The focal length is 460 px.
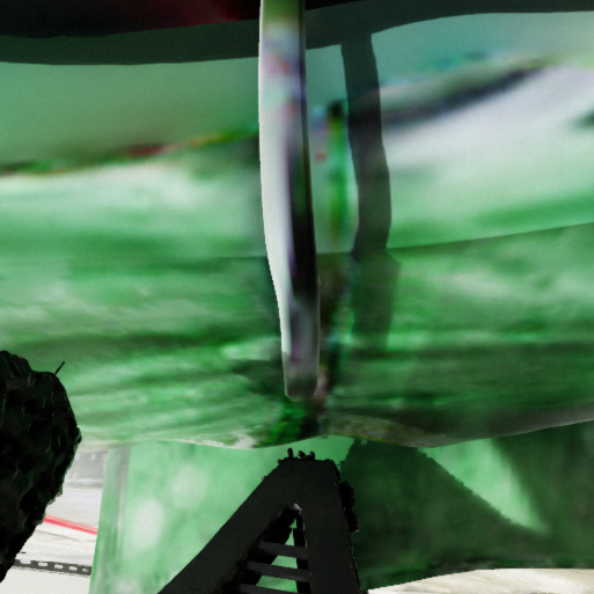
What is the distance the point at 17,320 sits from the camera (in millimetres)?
82

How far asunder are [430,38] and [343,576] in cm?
9.9

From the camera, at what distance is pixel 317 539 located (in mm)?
96

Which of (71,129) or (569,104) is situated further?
(71,129)

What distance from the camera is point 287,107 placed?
0.064 metres

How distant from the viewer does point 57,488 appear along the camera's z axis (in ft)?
0.240

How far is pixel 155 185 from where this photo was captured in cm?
7.8

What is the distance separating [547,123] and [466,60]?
1.7cm

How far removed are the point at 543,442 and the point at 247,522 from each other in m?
0.087

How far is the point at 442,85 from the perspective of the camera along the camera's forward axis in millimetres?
72

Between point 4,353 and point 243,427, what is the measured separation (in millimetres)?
61

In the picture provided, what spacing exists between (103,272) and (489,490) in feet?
0.366

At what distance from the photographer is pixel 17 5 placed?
0.261 feet

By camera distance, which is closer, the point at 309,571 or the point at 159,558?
the point at 309,571

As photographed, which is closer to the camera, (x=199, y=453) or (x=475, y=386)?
(x=475, y=386)

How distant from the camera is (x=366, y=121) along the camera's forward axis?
0.074 m

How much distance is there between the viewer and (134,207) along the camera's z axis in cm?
7.7

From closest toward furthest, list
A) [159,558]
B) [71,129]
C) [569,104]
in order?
[569,104] → [71,129] → [159,558]

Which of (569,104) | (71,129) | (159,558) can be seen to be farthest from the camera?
(159,558)

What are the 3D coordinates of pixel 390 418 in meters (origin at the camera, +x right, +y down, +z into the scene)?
(0.025, 0.033, 0.116)

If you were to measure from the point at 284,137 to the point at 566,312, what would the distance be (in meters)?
0.054

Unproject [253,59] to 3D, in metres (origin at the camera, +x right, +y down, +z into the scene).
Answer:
(-0.007, -0.041, 0.086)

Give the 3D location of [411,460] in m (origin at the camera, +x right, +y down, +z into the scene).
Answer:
(0.034, 0.049, 0.128)
